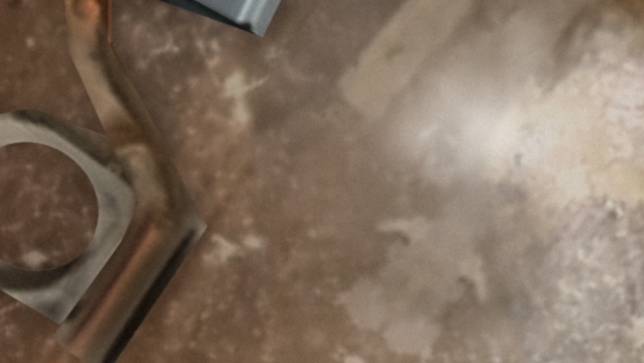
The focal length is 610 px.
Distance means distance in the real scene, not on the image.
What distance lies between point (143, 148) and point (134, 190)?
0.010 m

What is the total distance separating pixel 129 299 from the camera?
0.519ft

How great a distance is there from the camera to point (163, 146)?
151mm

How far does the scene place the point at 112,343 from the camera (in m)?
0.161

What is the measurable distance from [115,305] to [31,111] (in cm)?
5.1

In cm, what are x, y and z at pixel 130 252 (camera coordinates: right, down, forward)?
(-4.6, 1.7, 15.6)

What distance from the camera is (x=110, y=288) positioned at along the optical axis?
158 millimetres

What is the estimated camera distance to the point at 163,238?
0.154 m

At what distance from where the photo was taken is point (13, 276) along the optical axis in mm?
162

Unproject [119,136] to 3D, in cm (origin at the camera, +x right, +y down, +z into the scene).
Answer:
(-4.7, -1.1, 15.0)

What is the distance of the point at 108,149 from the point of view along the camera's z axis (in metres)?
0.153

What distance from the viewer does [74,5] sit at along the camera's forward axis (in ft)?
0.478

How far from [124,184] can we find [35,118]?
1.01 inches
